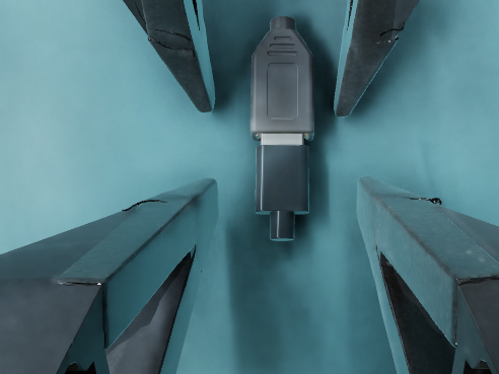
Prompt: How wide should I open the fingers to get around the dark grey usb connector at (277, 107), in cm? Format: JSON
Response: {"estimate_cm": 1.7}

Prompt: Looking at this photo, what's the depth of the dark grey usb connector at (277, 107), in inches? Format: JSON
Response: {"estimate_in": 6.8}

